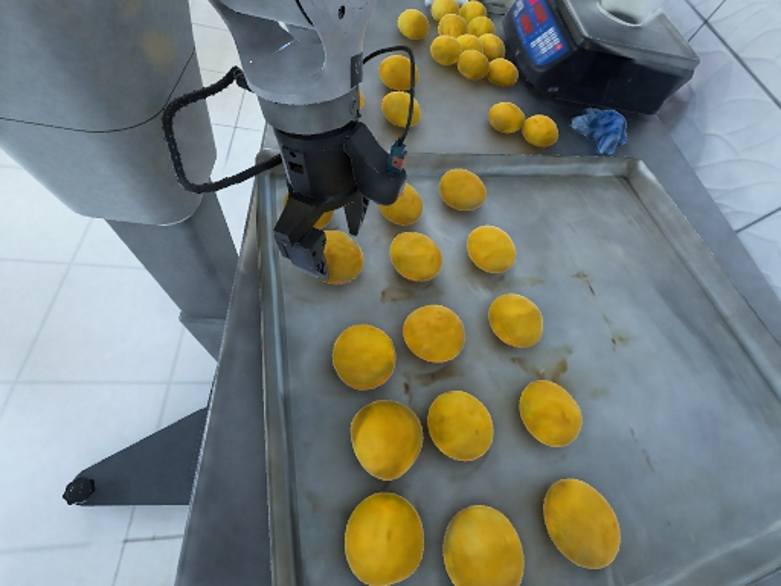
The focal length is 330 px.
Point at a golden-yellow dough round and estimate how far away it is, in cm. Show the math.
Pixel: (469, 551)
Edge pixels: (442, 545), (521, 545)
Span in the image = 521 − 442 = 79 px
True span ≈ 7.0 cm
Distance = focal length × true span ÷ span in the image = 330 × 7.0 ÷ 79 = 29.2 cm
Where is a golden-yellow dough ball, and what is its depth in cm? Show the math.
Pixel: (363, 359)
Edge pixels: (363, 325), (363, 390)
Span in the image = 390 − 325 = 65 px
True span ≈ 6.8 cm
Distance = focal length × true span ÷ span in the image = 330 × 6.8 ÷ 65 = 34.5 cm
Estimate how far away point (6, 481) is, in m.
0.938
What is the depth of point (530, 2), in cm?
78.5
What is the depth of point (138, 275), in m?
1.280
